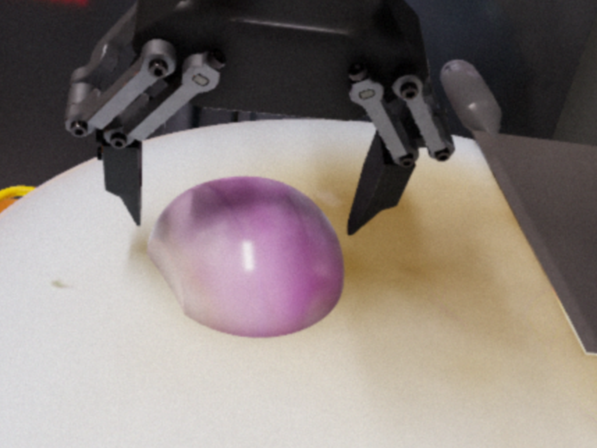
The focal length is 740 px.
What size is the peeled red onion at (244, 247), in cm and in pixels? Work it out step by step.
Physical size ~ 7.8 cm
Edges: (203, 182), (297, 332)
Size in pixels = sqrt((297 - 203)**2 + (332 - 182)**2) = 177 px
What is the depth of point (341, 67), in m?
0.232
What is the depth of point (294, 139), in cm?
44.4
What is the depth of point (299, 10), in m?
0.197
